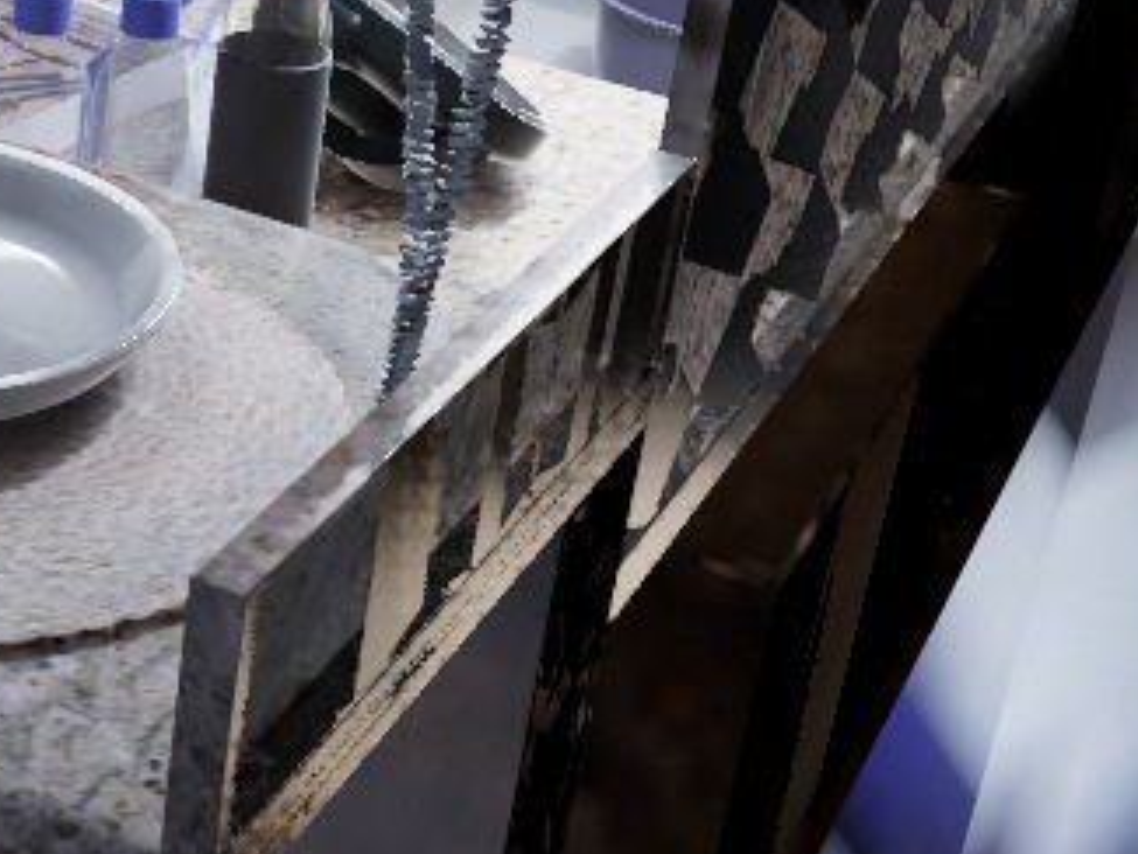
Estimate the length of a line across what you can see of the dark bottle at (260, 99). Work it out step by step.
Physical size ≈ 6.2 cm
Edge pixels: (214, 94), (325, 108)
Size in the image = √((325 - 214)² + (108 - 94)²) = 112 px
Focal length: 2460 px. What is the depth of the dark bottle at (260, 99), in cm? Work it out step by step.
Distance from the camera = focal length · physical size / size in the image = 2460 · 6.2 / 112 = 136.2 cm
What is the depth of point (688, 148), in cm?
113.0
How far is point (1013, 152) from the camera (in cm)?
260.3
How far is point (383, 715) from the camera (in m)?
0.947
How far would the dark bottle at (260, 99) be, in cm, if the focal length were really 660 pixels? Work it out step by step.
Distance from the camera = focal length · physical size / size in the image = 660 · 6.2 / 112 = 36.5 cm
